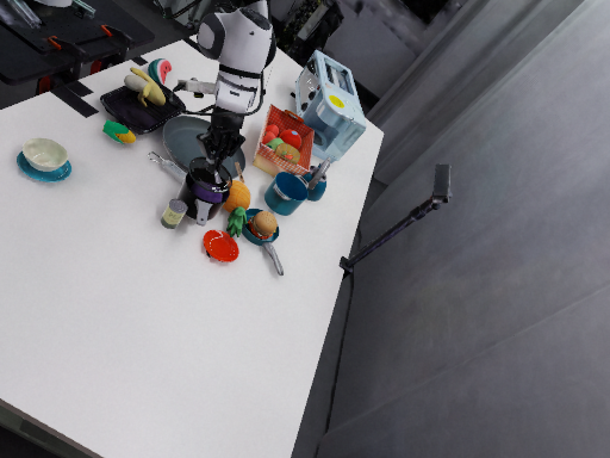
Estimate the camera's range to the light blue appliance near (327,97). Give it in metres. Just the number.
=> 1.44
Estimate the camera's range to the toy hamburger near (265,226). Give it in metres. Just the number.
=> 1.06
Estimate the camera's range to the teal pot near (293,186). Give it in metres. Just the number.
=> 1.27
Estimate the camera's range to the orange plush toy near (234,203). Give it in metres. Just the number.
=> 1.05
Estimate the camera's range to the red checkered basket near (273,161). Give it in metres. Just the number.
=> 1.27
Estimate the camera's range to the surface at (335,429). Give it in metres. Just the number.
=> 1.63
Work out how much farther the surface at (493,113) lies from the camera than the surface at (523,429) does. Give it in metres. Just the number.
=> 1.12
